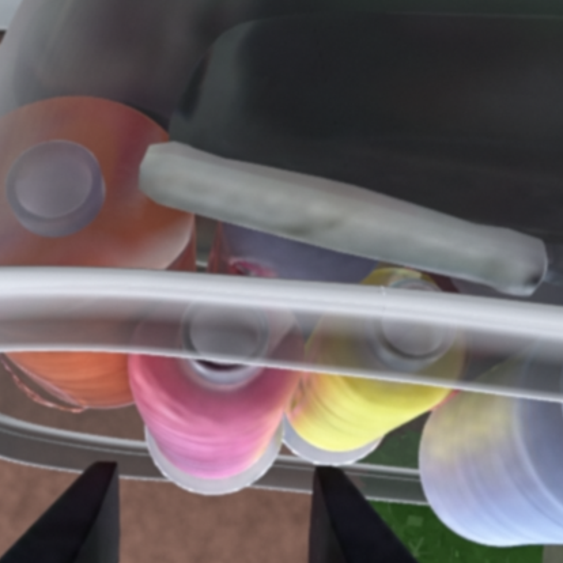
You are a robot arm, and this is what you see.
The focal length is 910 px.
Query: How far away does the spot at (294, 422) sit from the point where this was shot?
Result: Its depth is about 160 mm.
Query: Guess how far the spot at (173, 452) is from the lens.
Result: Roughly 130 mm from the viewpoint.
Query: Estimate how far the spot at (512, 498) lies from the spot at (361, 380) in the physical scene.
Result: That's roughly 27 mm.
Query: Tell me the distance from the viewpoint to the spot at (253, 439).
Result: I'd estimate 125 mm.
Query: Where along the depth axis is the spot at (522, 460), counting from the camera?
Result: The camera is 117 mm from the spot at (522, 460).
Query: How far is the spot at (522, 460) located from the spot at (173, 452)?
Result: Estimated: 47 mm.
